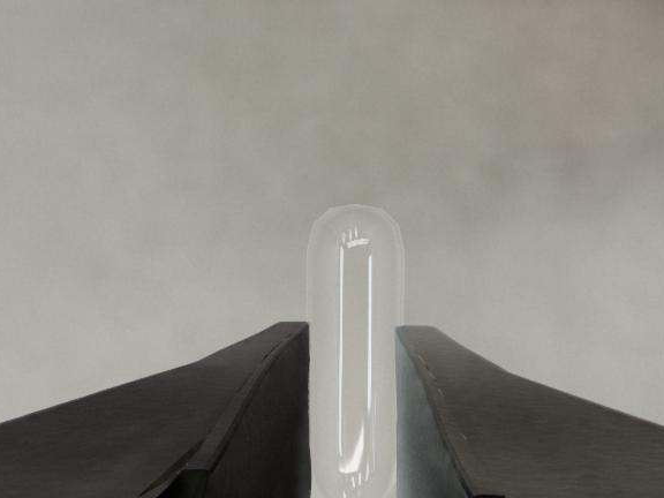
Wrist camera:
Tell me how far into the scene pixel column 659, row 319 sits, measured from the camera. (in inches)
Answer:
Roughly 6.6 inches.
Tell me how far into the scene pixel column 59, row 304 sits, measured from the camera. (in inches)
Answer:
Roughly 7.1 inches.
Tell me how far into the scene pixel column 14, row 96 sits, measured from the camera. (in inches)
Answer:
Roughly 7.1 inches.
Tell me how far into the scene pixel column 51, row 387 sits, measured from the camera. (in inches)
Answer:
Roughly 7.1 inches.
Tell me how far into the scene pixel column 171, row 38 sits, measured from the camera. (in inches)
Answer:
Roughly 7.0 inches.
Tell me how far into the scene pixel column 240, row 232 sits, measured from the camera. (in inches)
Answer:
Roughly 6.9 inches.
